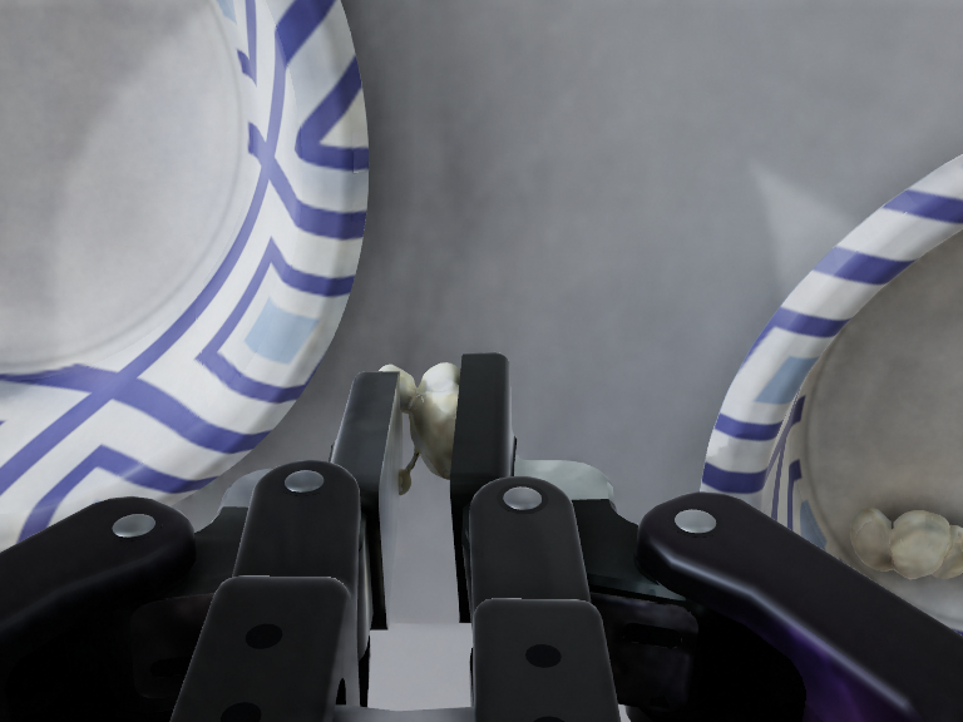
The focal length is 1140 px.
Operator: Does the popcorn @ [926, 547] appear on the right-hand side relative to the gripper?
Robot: yes
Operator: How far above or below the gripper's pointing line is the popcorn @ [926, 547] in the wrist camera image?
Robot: down 5.2 cm
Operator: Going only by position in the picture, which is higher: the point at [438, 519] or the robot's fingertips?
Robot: the robot's fingertips
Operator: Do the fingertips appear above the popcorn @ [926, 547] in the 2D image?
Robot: yes
